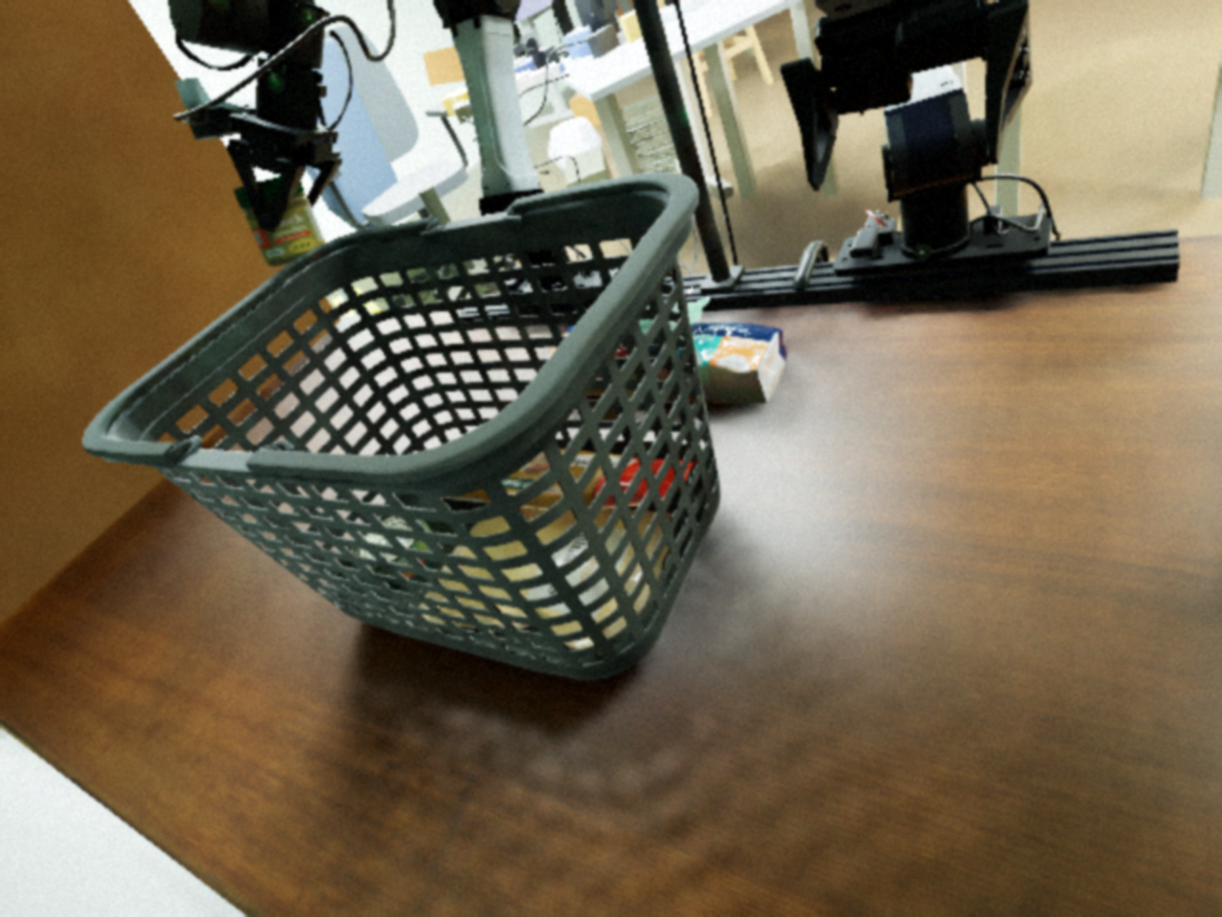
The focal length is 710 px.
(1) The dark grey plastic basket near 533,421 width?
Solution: It measures about 39.4 cm.
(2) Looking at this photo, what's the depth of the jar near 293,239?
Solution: 73.9 cm or so.
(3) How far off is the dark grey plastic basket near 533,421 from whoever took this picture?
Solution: Roughly 32.4 cm.
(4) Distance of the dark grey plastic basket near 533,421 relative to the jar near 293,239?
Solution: roughly 55.3 cm
